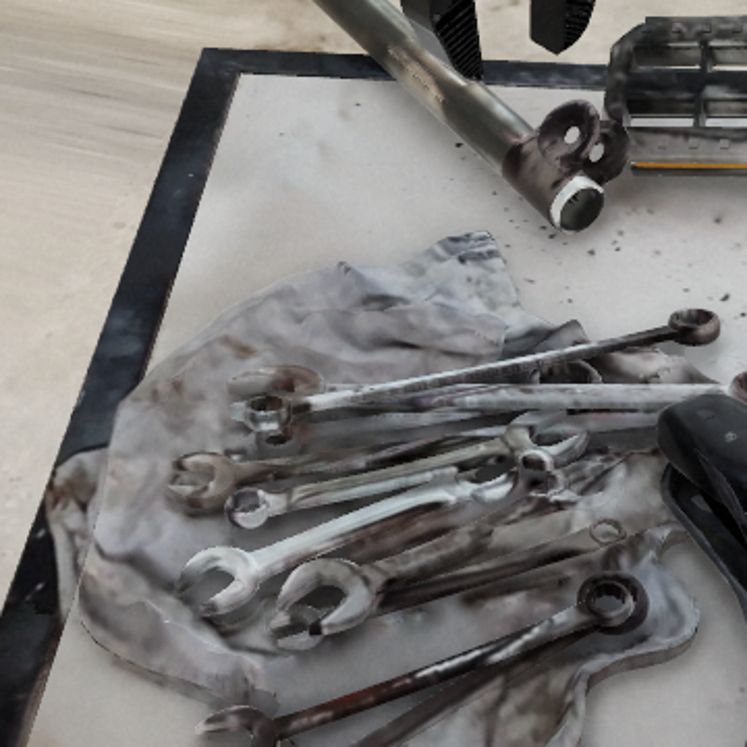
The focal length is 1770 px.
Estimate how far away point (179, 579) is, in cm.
67.1
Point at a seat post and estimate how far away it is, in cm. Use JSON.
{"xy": [542, 179], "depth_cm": 81.6}
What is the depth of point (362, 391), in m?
0.72
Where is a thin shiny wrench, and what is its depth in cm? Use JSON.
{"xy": [277, 418], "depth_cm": 70.3}
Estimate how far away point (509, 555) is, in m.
0.68
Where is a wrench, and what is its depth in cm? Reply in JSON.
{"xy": [505, 451], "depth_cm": 70.6}
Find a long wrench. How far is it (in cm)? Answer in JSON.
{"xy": [380, 735], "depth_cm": 61.8}
